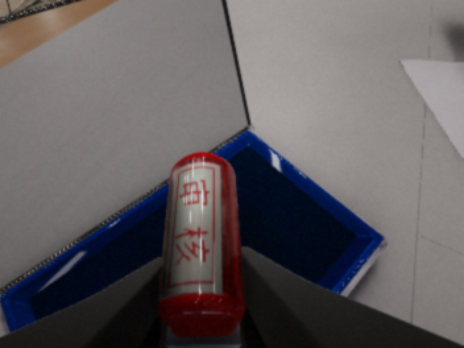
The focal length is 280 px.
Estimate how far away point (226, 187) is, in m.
0.07
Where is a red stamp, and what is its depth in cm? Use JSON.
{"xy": [215, 270], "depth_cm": 5.7}
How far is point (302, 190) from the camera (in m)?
0.14
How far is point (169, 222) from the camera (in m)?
0.07
